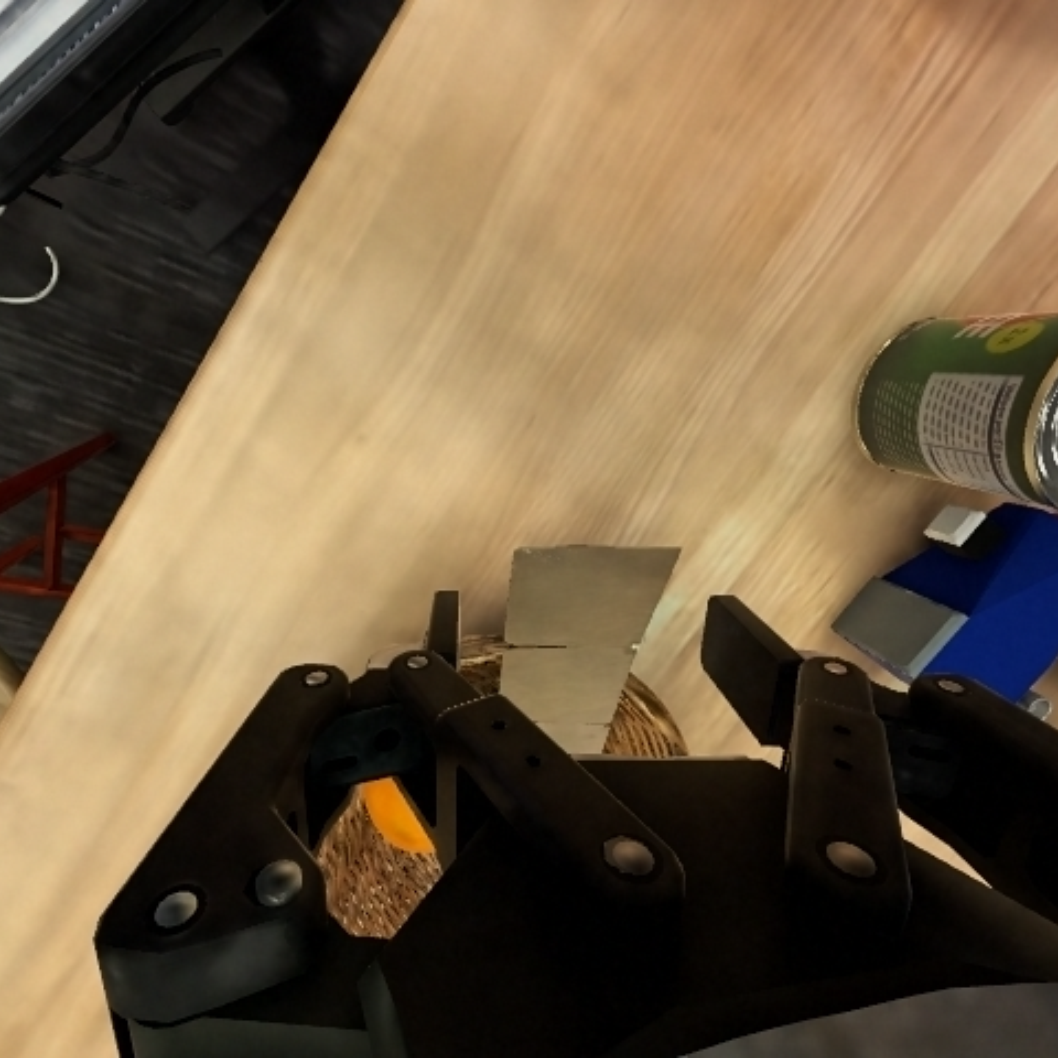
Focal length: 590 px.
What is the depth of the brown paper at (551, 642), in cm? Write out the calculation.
Physical size ≈ 4.4 cm
Edge pixels: (504, 637), (636, 651)
Size in pixels = √((636 - 504)² + (651 - 637)²) = 133 px
Depth = focal length · physical size / size in pixels = 590 · 4.4 / 133 = 19.5 cm
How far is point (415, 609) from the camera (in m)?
0.249
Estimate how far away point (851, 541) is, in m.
0.275
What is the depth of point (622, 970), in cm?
6.0
